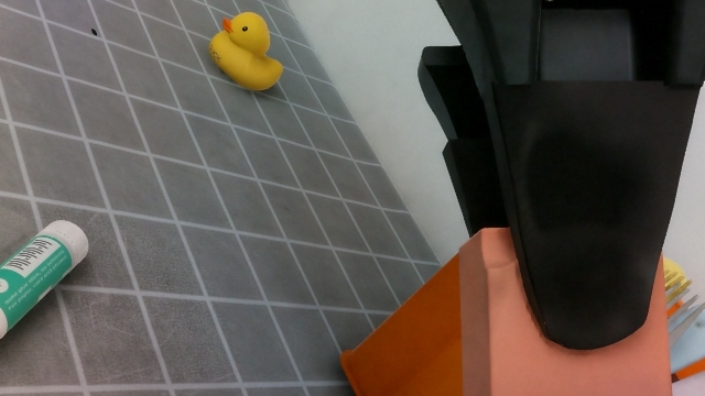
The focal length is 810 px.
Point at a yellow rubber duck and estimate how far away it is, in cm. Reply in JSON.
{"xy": [253, 69], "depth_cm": 55.9}
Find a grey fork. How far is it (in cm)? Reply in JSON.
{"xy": [675, 334], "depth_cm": 35.2}
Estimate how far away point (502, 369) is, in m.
0.154
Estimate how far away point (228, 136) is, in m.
0.506
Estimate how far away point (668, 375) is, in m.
0.154
